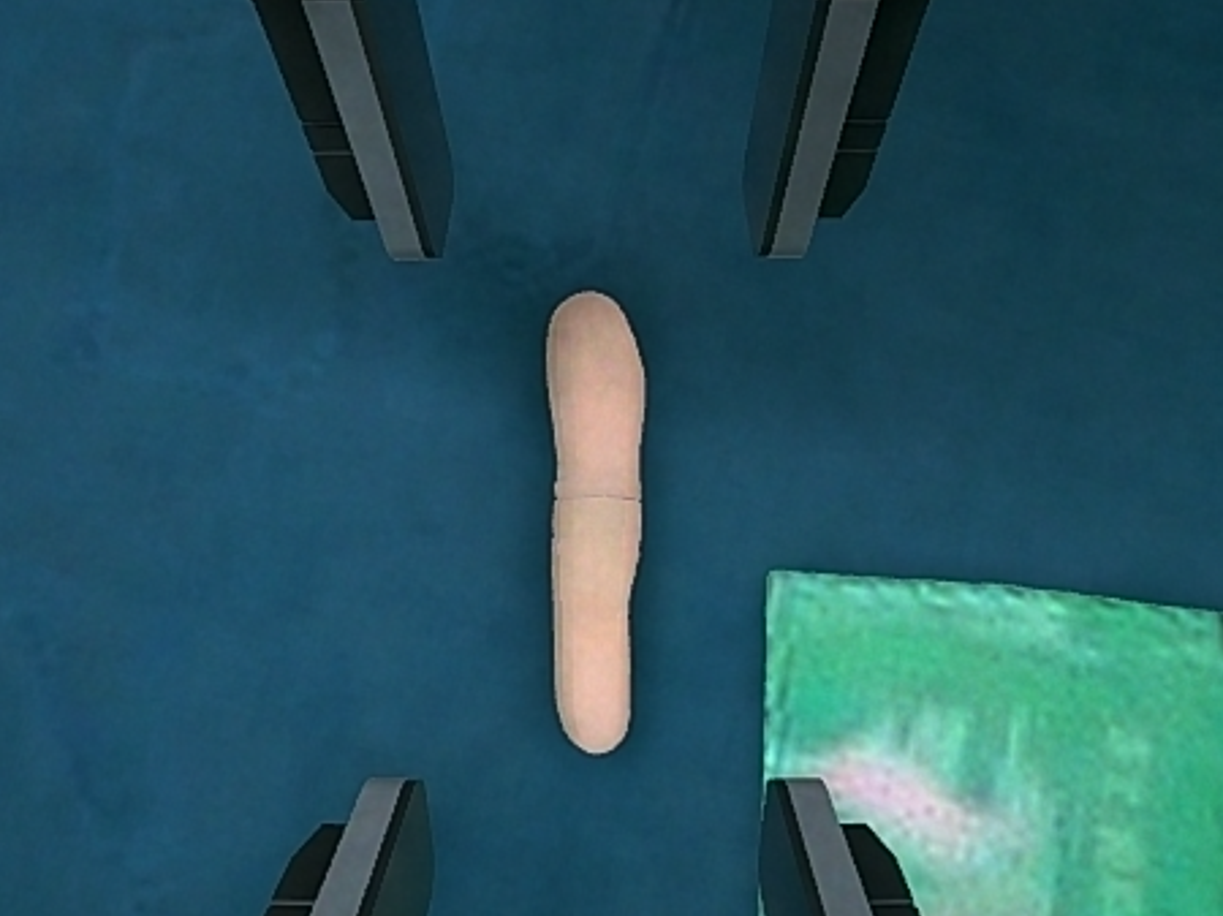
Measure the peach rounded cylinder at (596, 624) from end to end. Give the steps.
Actual size ≈ 4.7 cm
Opposite edges: (596, 498), (596, 752)
Apparent size = 752 − 498 = 254 px
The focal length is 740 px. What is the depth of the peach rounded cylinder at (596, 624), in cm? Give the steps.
Depth = focal length × actual size / apparent size = 740 × 4.7 / 254 = 13.7 cm
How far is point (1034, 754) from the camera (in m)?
0.140
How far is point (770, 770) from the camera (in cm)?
14.3
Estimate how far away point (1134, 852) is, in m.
0.138
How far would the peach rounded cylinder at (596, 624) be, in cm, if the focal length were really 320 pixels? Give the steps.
Depth = focal length × actual size / apparent size = 320 × 4.7 / 254 = 5.9 cm
